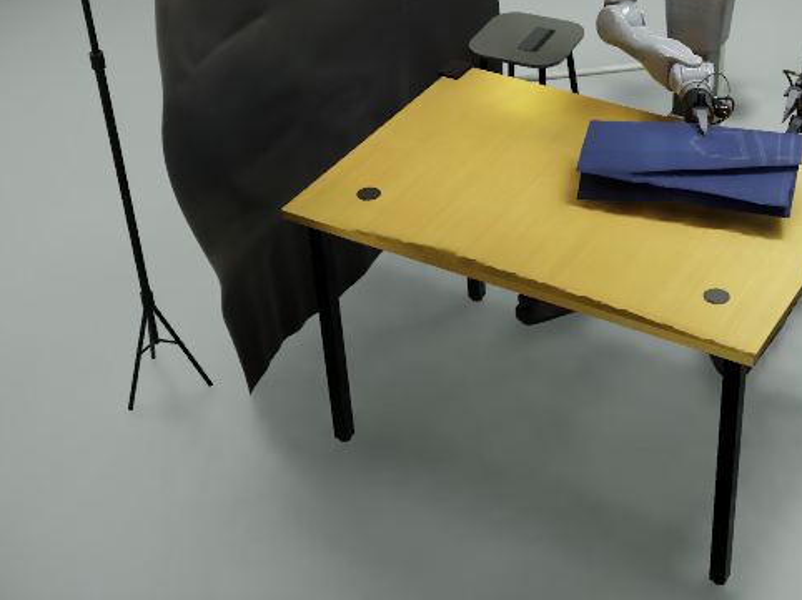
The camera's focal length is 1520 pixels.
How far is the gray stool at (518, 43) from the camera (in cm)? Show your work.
Physical size ≈ 30.2 cm
Edge pixels: (477, 33), (573, 57)
Size in pixels = √((573 − 477)² + (57 − 33)²) = 99 px
Depth = focal length × physical size / size in pixels = 1520 × 30.2 / 99 = 463.7 cm
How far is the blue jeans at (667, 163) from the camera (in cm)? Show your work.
Physical size ≈ 50.8 cm
Edge pixels: (579, 156), (796, 175)
Size in pixels = √((796 − 579)² + (175 − 156)²) = 218 px
Depth = focal length × physical size / size in pixels = 1520 × 50.8 / 218 = 354.2 cm
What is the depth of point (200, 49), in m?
3.779
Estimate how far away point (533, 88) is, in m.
4.052
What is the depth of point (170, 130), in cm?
369.3
